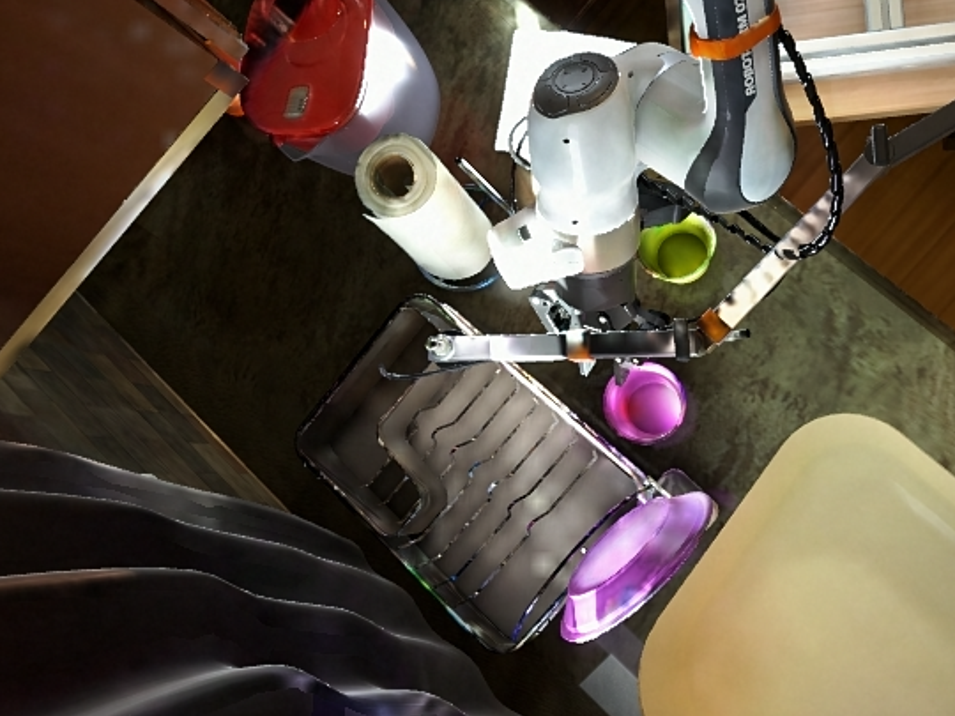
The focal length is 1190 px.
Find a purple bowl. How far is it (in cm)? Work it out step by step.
Position in the image: (607, 563)
Edge pixels: (560, 632), (701, 491)
Apparent size = sqrt((701 - 560)**2 + (632 - 491)**2) = 199 px
Real size ~ 18.2 cm
Distance = focal length * real size / apparent size = 1190 * 18.2 / 199 = 108.8 cm
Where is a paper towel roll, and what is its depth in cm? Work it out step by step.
Position in the image: (430, 227)
Edge pixels: (392, 240), (454, 178)
Apparent size = sqrt((454 - 392)**2 + (240 - 178)**2) = 88 px
Real size ~ 9.1 cm
Distance = focal length * real size / apparent size = 1190 * 9.1 / 88 = 123.1 cm
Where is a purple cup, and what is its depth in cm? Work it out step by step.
Position in the image: (637, 419)
Edge pixels: (608, 423), (682, 386)
Apparent size = sqrt((682 - 608)**2 + (423 - 386)**2) = 83 px
Real size ~ 8.4 cm
Distance = focal length * real size / apparent size = 1190 * 8.4 / 83 = 120.4 cm
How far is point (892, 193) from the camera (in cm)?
213.9
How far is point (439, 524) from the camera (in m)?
1.294
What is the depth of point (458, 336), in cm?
103.4
